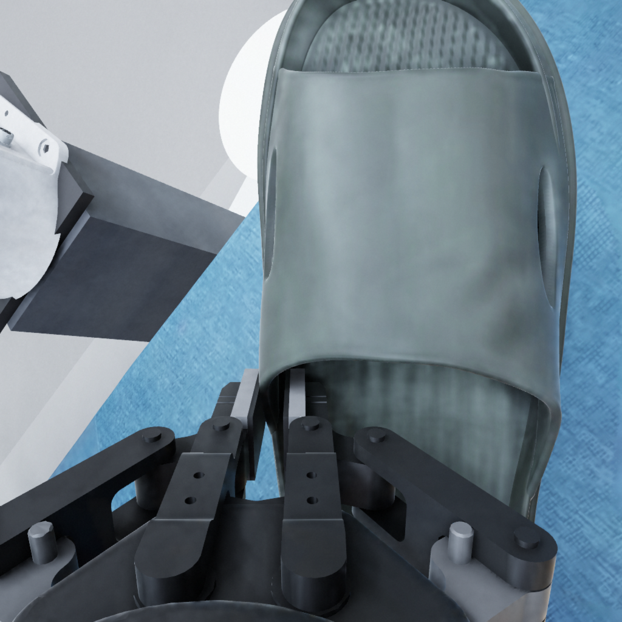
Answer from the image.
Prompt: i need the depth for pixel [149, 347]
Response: 0.437 metres.

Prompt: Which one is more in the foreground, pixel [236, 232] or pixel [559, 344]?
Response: Pixel [559, 344].

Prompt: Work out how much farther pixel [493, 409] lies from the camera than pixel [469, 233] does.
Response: 0.039 metres.

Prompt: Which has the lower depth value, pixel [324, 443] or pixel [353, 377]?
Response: Pixel [324, 443].

